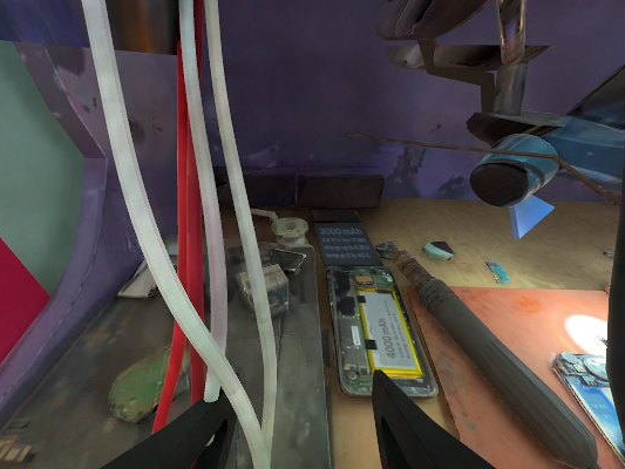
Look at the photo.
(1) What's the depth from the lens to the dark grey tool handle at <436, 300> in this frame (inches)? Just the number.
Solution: 9.9
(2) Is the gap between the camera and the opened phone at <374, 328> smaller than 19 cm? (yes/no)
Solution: No
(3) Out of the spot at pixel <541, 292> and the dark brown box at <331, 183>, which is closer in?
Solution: spot at pixel <541, 292>
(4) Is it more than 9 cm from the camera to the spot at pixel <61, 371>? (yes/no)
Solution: Yes
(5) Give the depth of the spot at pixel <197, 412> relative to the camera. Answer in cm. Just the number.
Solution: 7.2
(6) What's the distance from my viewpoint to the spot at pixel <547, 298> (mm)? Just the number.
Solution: 289
